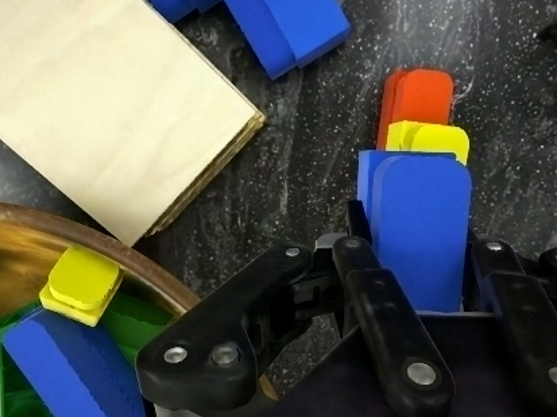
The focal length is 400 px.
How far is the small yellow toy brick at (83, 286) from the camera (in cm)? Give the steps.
Real span ~ 3.7 cm
Opposite edges: (51, 270), (110, 300)
Span in pixels = sqrt((110 - 51)**2 + (300 - 270)**2) = 66 px
Depth = focal length * real span / span in pixels = 400 * 3.7 / 66 = 22.4 cm
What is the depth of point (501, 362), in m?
0.08
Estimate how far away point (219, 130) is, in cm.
22.6
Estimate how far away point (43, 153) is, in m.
0.23
